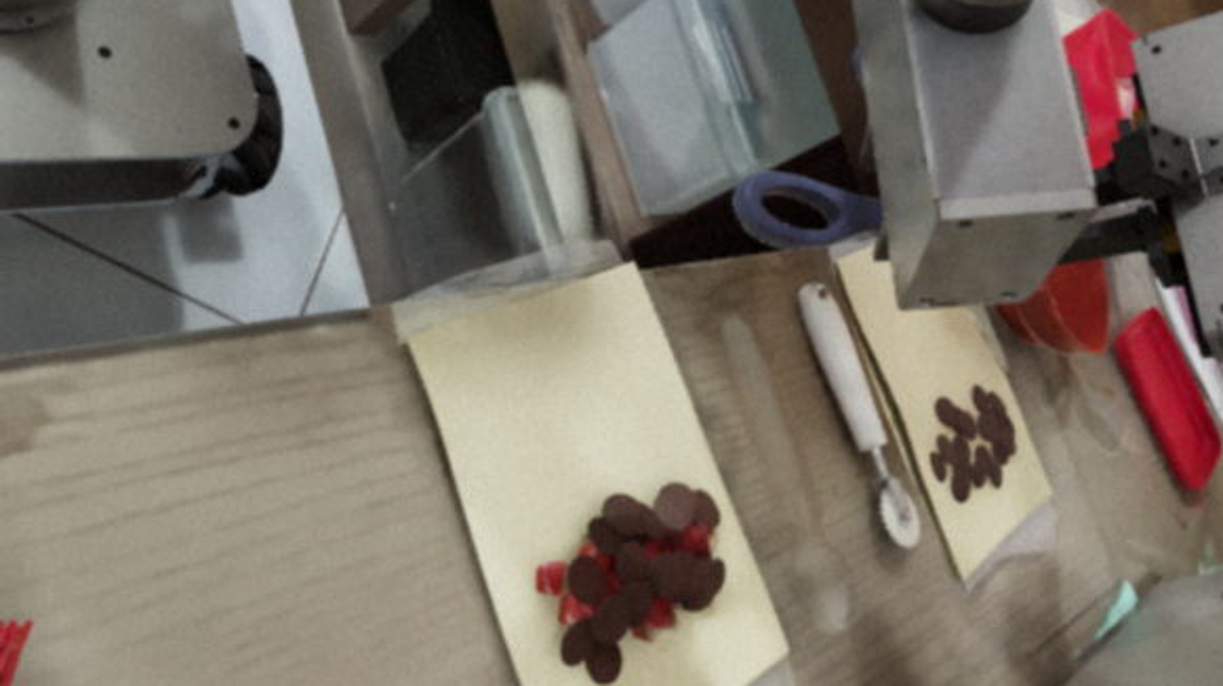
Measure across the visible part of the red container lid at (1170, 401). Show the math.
True size: about 17.2 cm
Opposite edges: (1130, 320), (1209, 477)
Size in the image = sqrt((1209 - 1130)^2 + (477 - 320)^2) = 176 px
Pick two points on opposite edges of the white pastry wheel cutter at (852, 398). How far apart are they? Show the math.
True size: about 17.5 cm
Opposite edges: (808, 284), (910, 547)
Size in the image = sqrt((910 - 808)^2 + (547 - 284)^2) = 282 px
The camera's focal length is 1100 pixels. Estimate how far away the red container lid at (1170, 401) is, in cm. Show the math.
Depth = focal length * true size / size in the image = 1100 * 17.2 / 176 = 107.5 cm
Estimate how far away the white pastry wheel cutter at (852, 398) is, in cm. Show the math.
Depth = focal length * true size / size in the image = 1100 * 17.5 / 282 = 68.3 cm
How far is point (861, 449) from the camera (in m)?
0.70
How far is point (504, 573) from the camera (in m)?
0.49
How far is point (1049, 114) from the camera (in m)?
0.31
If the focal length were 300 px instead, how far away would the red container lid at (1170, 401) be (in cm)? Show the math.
Depth = focal length * true size / size in the image = 300 * 17.2 / 176 = 29.3 cm
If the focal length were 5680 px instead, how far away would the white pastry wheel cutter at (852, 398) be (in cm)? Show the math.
Depth = focal length * true size / size in the image = 5680 * 17.5 / 282 = 352.5 cm
